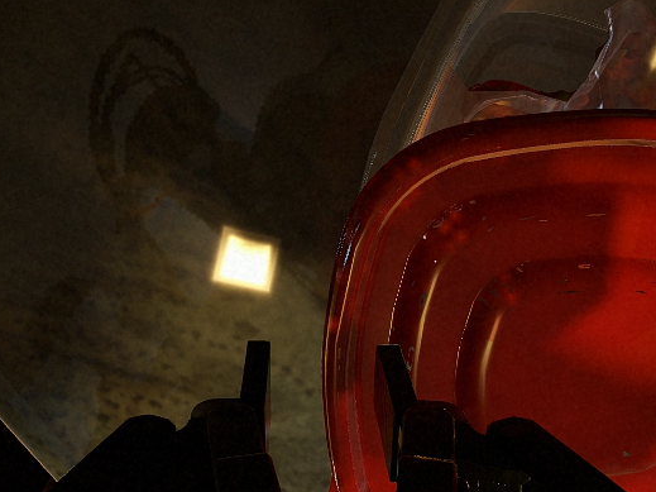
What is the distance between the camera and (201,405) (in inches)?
7.38

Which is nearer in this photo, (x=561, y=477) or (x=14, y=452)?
(x=561, y=477)

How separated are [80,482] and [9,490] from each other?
570mm

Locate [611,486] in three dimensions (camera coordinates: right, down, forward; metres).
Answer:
(0.058, 0.050, 0.153)

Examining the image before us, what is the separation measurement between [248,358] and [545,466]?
84mm

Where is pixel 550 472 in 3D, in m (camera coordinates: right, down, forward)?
(0.047, 0.048, 0.157)

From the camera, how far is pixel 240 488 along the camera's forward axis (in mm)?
142

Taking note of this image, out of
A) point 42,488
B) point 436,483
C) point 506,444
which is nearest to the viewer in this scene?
point 436,483

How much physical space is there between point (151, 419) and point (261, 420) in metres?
0.03

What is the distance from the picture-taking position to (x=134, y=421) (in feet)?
0.55

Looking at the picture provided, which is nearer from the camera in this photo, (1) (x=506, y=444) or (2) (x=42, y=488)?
(1) (x=506, y=444)

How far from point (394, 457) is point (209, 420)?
4.9 centimetres

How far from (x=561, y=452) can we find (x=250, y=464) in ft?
0.23

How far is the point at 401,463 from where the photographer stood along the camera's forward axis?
152 millimetres

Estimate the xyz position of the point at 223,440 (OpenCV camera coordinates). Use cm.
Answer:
(-2.4, 4.4, 16.3)

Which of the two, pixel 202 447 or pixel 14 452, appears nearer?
pixel 202 447

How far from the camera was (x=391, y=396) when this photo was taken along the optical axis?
0.621 ft

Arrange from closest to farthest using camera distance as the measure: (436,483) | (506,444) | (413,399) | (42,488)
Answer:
(436,483) < (506,444) < (413,399) < (42,488)

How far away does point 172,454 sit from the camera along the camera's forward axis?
0.17 m

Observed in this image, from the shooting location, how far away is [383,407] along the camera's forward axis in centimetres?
20.5

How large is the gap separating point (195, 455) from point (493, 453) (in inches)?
2.69

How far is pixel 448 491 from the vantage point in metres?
0.14

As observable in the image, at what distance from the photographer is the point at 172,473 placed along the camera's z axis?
0.17 metres
